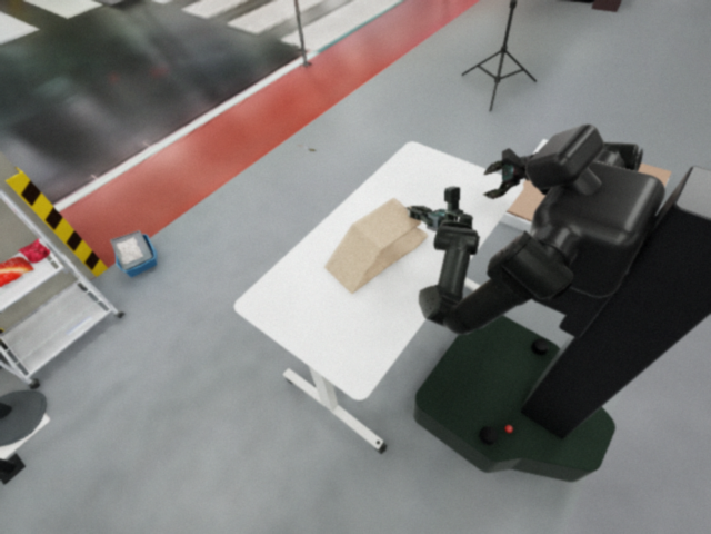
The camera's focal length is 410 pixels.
[INFO] the rack near [11, 292] range from camera: 2.02 m.
[INFO] pixel [400, 504] range from camera: 1.75 m.
[INFO] pixel [266, 189] distance from lens: 3.09 m.
[INFO] measured depth of the brown towel near [374, 250]: 1.42 m.
[INFO] distant one of the snack bag near [18, 268], the blue bin near [141, 249]: The blue bin.
[INFO] pixel [624, 432] z-depth: 1.86 m.
[INFO] line length the snack bag near [18, 268] to pixel [400, 504]: 2.16 m.
[INFO] 3D distance between pixel [178, 482] and the blue bin near [141, 249]: 1.48 m.
